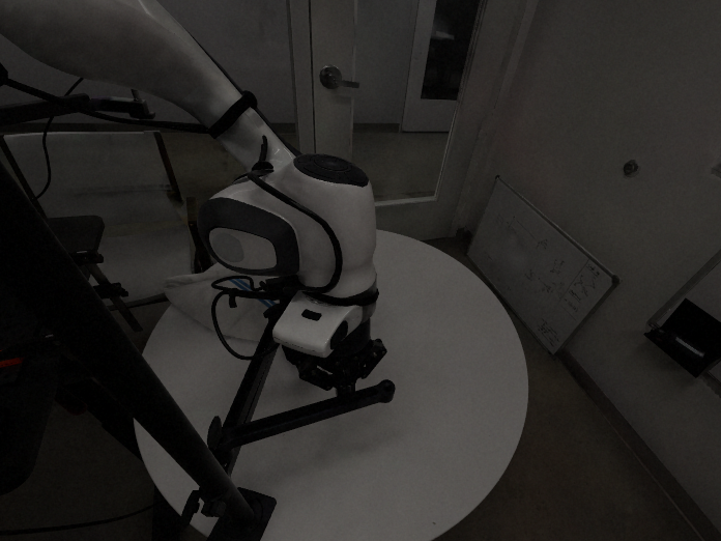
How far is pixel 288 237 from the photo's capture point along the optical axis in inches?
13.51

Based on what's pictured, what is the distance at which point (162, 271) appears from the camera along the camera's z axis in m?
1.427

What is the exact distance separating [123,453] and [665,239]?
2.067 m

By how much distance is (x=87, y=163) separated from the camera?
1.423m

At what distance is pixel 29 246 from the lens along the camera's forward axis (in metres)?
0.188

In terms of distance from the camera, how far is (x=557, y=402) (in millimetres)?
1468

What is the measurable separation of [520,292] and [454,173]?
804 millimetres

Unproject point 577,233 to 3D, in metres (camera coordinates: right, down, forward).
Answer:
(1.019, -0.170, 1.429)

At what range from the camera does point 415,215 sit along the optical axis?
213.5 centimetres

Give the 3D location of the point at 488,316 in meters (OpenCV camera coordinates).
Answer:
(0.378, 0.133, 0.922)

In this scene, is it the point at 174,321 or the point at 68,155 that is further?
the point at 68,155

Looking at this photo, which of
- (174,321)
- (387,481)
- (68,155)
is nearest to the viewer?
(387,481)

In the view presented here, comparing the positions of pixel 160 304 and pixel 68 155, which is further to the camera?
pixel 160 304

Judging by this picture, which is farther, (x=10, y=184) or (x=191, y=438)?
(x=191, y=438)

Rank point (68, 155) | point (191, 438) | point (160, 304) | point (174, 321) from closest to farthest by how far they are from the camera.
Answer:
point (191, 438), point (174, 321), point (68, 155), point (160, 304)

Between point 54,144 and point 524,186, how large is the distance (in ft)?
6.263

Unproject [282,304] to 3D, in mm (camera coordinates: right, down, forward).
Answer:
(-121, 60, 625)

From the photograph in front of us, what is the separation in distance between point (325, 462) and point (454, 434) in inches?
10.34

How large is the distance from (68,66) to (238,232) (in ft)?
0.608

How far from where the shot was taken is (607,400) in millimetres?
1388

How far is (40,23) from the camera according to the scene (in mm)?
307

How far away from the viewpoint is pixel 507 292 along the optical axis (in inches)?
75.33

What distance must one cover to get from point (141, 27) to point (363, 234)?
0.818 ft
